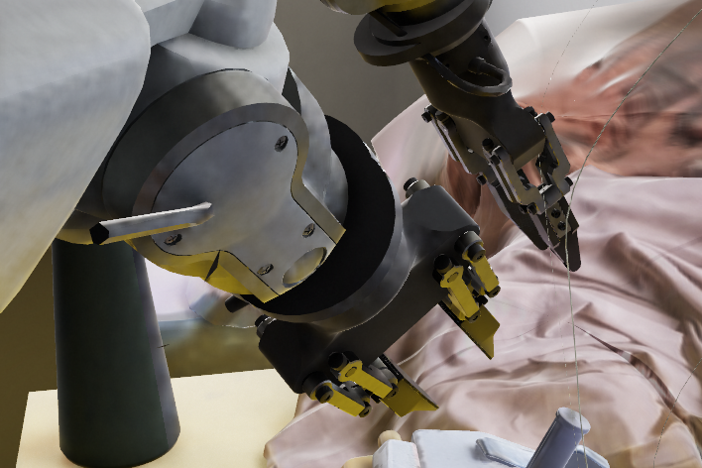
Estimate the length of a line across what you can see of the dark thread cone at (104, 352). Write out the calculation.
Real size ≈ 6.4 cm
Opposite edges: (55, 355), (164, 350)
Size in pixels = √((164 − 55)² + (355 − 350)²) = 109 px
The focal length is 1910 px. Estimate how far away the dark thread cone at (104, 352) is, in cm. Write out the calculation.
Distance from the camera = focal length × real size / size in pixels = 1910 × 6.4 / 109 = 112.1 cm
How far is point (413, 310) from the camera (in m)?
0.730
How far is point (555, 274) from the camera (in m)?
1.193
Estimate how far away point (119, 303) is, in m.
1.121
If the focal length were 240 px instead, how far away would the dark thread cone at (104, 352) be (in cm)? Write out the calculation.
Distance from the camera = focal length × real size / size in pixels = 240 × 6.4 / 109 = 14.1 cm
